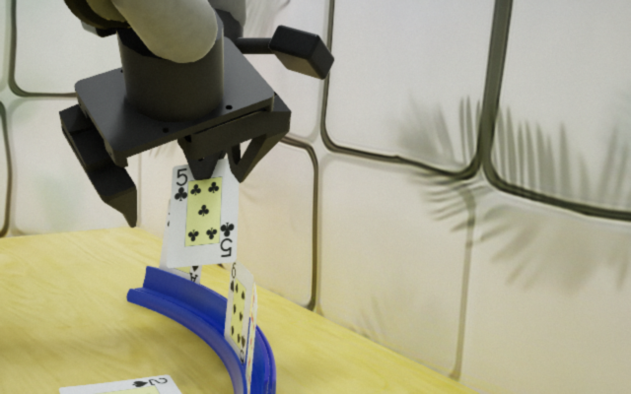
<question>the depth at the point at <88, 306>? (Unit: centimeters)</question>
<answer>71.1</answer>
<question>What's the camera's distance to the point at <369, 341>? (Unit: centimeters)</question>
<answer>69.5</answer>
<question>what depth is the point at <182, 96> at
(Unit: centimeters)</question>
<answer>37.4</answer>
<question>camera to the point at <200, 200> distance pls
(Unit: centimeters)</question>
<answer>56.2</answer>
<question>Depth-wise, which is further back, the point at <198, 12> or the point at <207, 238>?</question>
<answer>point at <207, 238></answer>
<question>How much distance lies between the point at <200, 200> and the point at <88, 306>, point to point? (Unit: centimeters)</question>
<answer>23.3</answer>
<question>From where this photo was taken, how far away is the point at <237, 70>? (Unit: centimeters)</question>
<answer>42.1</answer>
